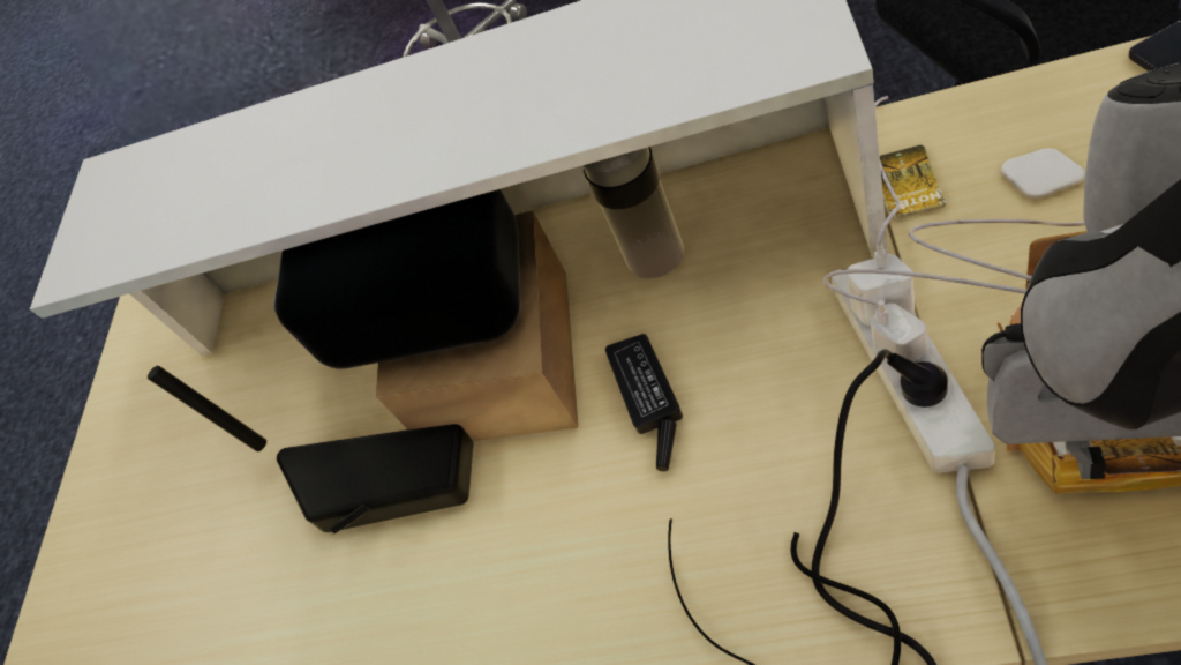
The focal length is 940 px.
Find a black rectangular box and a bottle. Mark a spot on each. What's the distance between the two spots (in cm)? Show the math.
Black rectangular box: pixel (403, 479), depth ≈ 90.8 cm
Bottle: pixel (640, 228), depth ≈ 93.3 cm
Difference across the image ≈ 33.5 cm
Depth difference = 93.3 - 90.8 = 2.5 cm
Total distance = sqrt(difference across the image^2 + depth difference^2) = sqrt(33.5^2 + 2.5^2) = 33.6 cm
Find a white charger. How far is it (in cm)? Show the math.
Location: (905, 340)
Opposite edges: (870, 321), (927, 340)
Span in the image = sqrt((927 - 870)^2 + (340 - 321)^2) = 60 px
Actual span ≈ 4.8 cm
Distance from the camera = focal length * actual span / span in the image = 940 * 4.8 / 60 = 75.2 cm
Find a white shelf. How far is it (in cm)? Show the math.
Location: (481, 105)
Opposite edges: (60, 226), (875, 107)
Span in the image = sqrt((875 - 60)^2 + (226 - 107)^2) = 824 px
Actual span ≈ 80.2 cm
Distance from the camera = focal length * actual span / span in the image = 940 * 80.2 / 824 = 91.5 cm
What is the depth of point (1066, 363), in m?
0.462
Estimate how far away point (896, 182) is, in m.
0.968
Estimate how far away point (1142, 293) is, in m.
0.411
